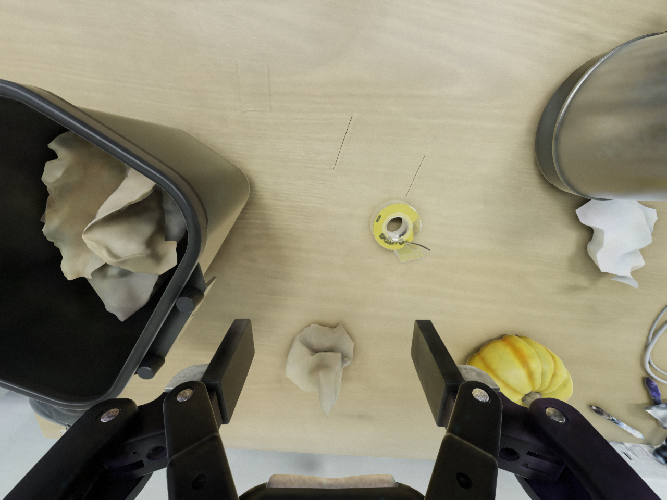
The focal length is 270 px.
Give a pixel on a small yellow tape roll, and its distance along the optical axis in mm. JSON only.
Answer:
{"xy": [377, 221], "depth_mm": 290}

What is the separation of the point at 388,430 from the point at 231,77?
0.540 m

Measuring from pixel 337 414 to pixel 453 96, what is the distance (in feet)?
1.524

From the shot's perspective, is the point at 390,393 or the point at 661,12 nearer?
the point at 661,12

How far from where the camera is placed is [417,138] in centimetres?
28.1

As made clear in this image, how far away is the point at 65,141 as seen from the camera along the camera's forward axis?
0.170 meters

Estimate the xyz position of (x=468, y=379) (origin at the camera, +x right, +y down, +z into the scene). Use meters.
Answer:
(0.047, 0.045, 0.093)

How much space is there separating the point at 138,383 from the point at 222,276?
0.230 m

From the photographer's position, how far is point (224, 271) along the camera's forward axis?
33.1 cm

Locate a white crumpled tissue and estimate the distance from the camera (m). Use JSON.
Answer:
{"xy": [615, 245], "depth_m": 0.302}

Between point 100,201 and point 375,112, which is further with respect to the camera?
point 375,112

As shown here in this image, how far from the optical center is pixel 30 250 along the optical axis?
8.09 inches

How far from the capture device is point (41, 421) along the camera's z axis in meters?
0.417

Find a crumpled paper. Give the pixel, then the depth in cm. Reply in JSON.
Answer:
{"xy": [322, 367], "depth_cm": 32.8}

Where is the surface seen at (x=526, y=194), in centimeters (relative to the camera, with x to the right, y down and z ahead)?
(22.2, -6.4, 30.5)

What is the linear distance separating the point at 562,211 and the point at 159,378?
584mm

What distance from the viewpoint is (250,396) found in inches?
16.08

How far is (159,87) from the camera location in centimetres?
25.8

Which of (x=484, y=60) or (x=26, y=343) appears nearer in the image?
(x=26, y=343)

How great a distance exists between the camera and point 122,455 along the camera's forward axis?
7.4 centimetres
